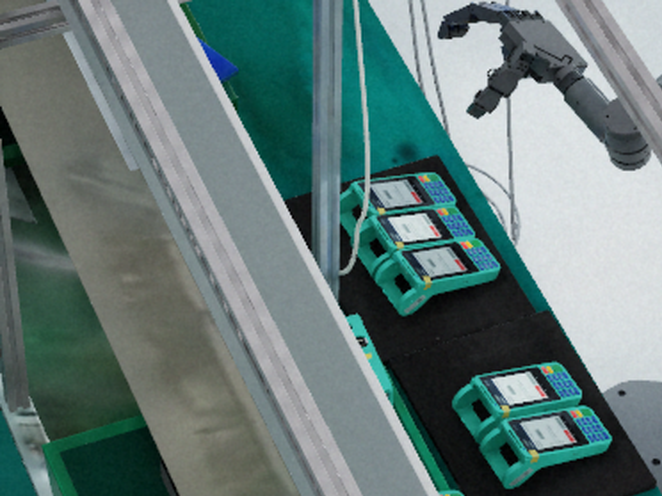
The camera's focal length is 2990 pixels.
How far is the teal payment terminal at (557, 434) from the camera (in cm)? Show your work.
Real size ≈ 16.6 cm
Edges: (489, 462), (597, 418)
Apparent size = √((597 − 489)² + (462 − 418)²) = 117 px
Distance = focal length × real size ÷ apparent size = 2990 × 16.6 ÷ 117 = 424.2 cm
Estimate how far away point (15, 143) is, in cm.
438.0
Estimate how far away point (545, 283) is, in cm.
534.7
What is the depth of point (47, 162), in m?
4.231
